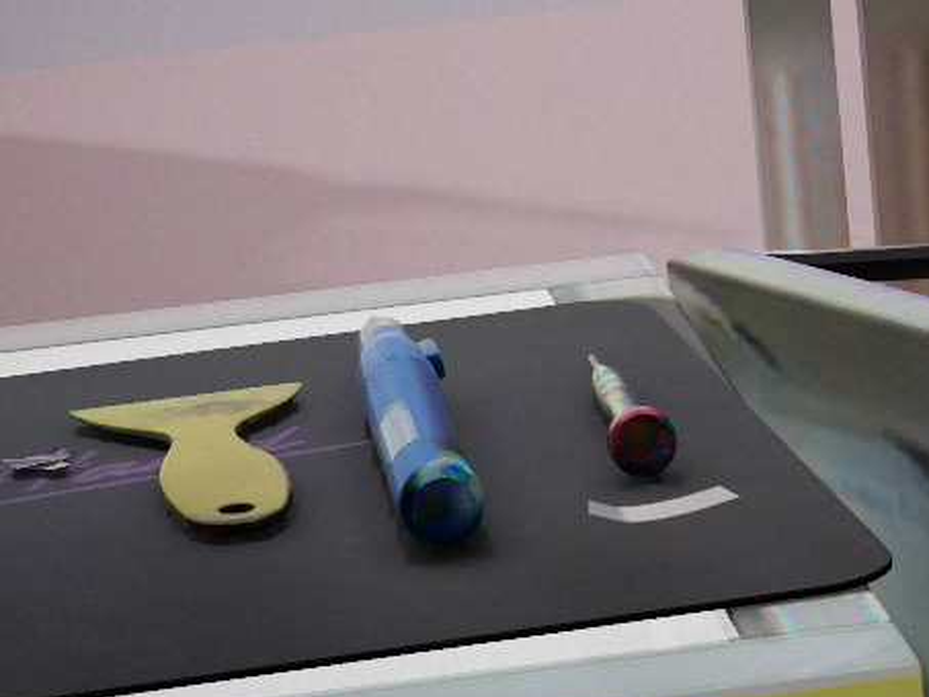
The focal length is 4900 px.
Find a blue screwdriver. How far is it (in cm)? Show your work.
Pixel: (415, 427)
Endpoints: (375, 441), (453, 417)
Span in the image = sqrt((453 - 375)^2 + (441 - 417)^2) = 82 px
Physical span ≈ 2.0 cm
Depth = focal length * physical span / span in the image = 4900 * 2.0 / 82 = 119.5 cm
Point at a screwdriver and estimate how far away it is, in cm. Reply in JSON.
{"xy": [632, 443], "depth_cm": 112.3}
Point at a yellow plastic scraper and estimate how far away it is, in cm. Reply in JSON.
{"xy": [208, 445], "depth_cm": 117.6}
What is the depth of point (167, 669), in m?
1.014
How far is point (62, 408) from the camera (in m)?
1.244
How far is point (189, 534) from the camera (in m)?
1.116
